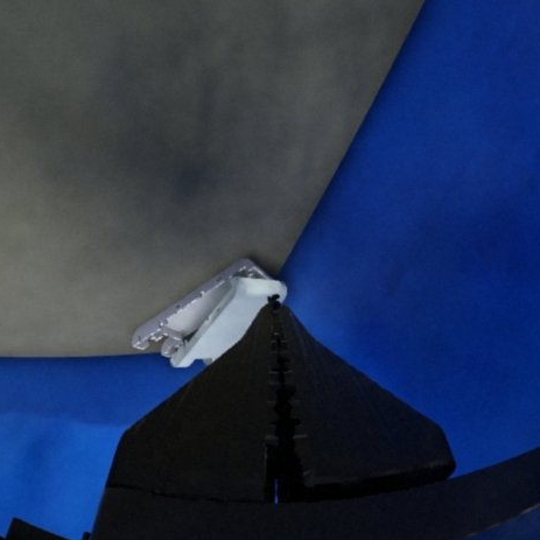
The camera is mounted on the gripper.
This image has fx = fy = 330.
- Is the point at (261,133) farther from the camera than the point at (484,154), or is it the other way around?
- The point at (261,133).
- From the point at (211,120), how far is the point at (294,55)? [cm]
- I get 4.3 cm.
- What's the depth of the point at (364,77) in this frame? [cm]
- Looks like 13.1 cm.
- Measure the point at (261,133) to the point at (184,104), straight line. [cm]
- I'd say 3.8 cm.
- State how much farther from the camera the point at (294,55) is than the point at (146,42). [cm]
- Close to 2.4 cm.
- Depth of the point at (184,104) from the viewer? [cm]
- Roughly 11.2 cm from the viewpoint.
